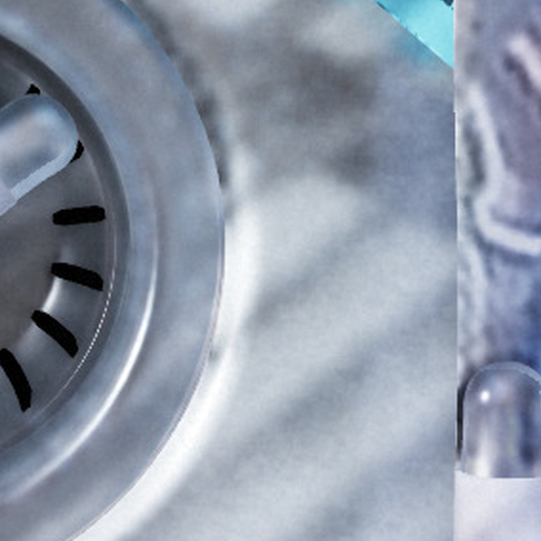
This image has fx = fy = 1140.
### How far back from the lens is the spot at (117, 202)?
~194 mm

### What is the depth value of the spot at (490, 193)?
~145 mm

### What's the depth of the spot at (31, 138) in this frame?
~185 mm

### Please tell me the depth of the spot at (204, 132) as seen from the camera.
~184 mm

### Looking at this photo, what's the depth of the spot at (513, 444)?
~145 mm

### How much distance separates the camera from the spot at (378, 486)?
~187 mm

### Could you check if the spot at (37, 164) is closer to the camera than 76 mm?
no

